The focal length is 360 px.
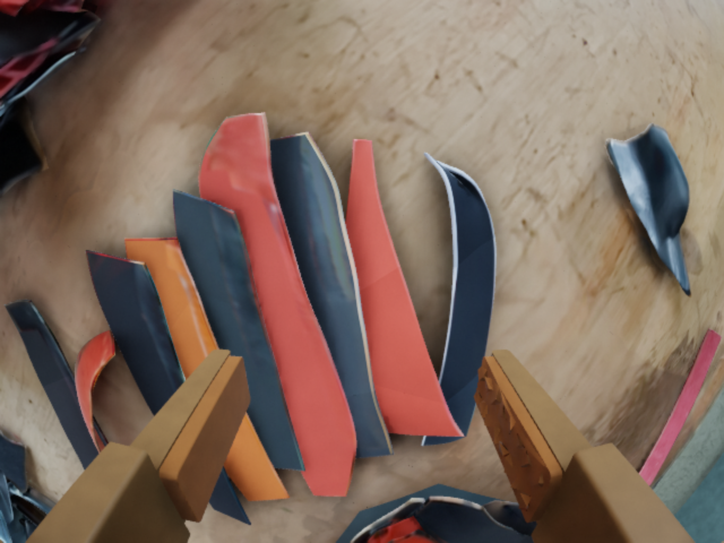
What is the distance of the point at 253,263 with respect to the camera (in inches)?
5.56

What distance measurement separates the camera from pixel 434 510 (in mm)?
153

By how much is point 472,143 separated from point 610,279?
0.369ft

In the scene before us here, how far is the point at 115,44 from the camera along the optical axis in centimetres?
12.1

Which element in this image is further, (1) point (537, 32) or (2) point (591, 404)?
(2) point (591, 404)

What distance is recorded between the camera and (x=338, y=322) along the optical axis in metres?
0.146

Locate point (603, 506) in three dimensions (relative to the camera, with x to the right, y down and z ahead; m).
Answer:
(0.028, 0.027, 0.028)

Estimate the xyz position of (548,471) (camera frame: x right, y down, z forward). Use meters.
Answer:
(0.026, 0.028, 0.039)

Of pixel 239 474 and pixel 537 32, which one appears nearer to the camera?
pixel 537 32

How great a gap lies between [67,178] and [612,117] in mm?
291

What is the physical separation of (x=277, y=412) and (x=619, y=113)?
24.3 cm

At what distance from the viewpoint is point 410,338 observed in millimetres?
146

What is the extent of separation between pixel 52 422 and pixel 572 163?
1.128 ft

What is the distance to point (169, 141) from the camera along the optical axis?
13.5 cm

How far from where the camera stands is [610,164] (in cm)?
15.5

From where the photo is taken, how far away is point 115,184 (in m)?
0.135

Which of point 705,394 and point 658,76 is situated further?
point 705,394
